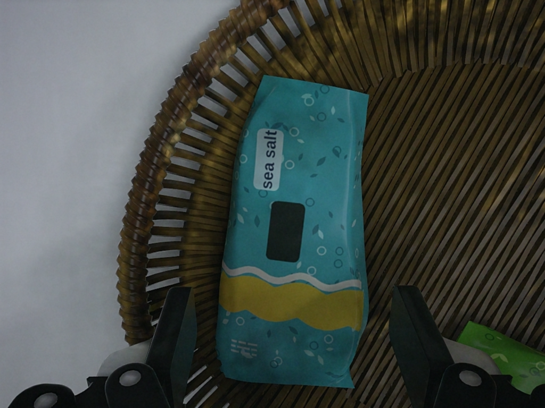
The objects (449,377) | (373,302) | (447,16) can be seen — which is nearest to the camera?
(449,377)

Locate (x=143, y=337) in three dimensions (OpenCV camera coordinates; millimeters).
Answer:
(-44, 45, 158)

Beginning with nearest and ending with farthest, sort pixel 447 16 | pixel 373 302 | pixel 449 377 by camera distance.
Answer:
1. pixel 449 377
2. pixel 447 16
3. pixel 373 302

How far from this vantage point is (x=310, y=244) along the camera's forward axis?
171mm

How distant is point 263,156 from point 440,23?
80 millimetres

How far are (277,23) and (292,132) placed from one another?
3.7 cm

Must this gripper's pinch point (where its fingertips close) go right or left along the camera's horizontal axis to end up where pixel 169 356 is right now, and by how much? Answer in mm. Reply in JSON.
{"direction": "left", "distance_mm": 34}

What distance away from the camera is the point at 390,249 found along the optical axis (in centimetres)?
18.8

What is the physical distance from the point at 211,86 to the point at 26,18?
0.305ft

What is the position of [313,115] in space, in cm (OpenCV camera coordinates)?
(1.5, -3.2, 16.6)

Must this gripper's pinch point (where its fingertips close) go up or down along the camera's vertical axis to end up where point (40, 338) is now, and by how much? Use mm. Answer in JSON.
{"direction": "down", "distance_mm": 34}

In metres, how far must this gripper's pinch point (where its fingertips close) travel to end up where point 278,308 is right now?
0.01

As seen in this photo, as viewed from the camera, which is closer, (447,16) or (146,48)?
(447,16)

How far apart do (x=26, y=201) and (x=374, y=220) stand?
0.16 metres

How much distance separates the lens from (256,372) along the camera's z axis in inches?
6.99

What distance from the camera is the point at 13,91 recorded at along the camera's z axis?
21.7cm

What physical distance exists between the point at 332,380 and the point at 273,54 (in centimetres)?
12.0

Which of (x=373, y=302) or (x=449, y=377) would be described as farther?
(x=373, y=302)

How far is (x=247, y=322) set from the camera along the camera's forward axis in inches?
6.89

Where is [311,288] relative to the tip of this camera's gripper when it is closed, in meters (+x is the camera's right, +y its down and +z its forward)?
(0.007, -0.001, 0.009)

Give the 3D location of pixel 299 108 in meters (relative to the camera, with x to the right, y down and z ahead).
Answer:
(0.010, -0.034, 0.166)

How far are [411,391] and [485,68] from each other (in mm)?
121

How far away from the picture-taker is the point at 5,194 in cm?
22.2

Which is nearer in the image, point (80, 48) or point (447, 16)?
point (447, 16)

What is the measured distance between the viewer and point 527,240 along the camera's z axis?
179 mm

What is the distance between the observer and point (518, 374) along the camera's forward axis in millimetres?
168

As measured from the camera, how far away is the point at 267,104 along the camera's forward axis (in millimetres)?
166
